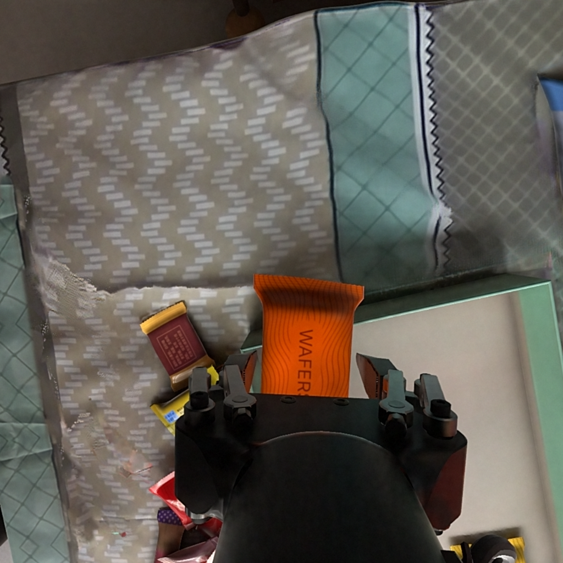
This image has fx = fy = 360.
distance point (x=512, y=99) to the orange biscuit packet at (x=318, y=325)	25.3 cm
more distant of point (x=505, y=119) / the orange biscuit packet at (x=318, y=325)	Point (x=505, y=119)
measured depth of point (x=327, y=387)	21.2 cm
point (x=202, y=486)/point (x=501, y=272) closer to camera	Point (x=202, y=486)
point (x=512, y=99) distance to camera	28.9 cm
point-to-point distance point (x=327, y=387)–point (x=501, y=272)	18.9 cm
sensor-to-point (x=249, y=168) distance	30.4 cm
